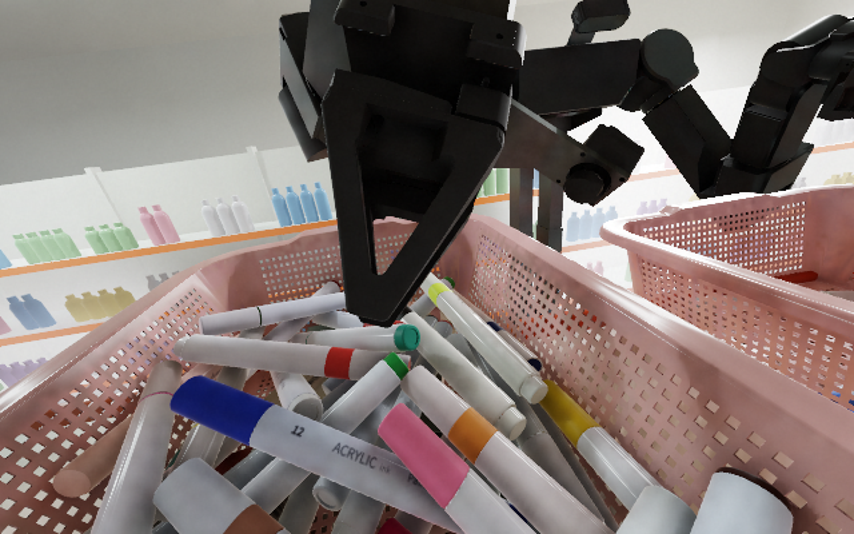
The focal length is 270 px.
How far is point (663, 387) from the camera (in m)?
0.095
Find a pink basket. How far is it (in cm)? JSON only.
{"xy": [827, 214], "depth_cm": 25.2}
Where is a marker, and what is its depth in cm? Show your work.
Position in the image: (511, 466)
Edges: (488, 479), (516, 447)
Span in the image = sqrt((516 - 488)^2 + (479 - 447)^2) = 43 px
True span: about 1.5 cm
Distance = focal length * true span / span in the image = 270 * 1.5 / 43 = 9.4 cm
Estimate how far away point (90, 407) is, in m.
0.122
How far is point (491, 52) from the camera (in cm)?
8.9
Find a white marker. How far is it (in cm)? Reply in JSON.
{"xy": [267, 425], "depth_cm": 9.3}
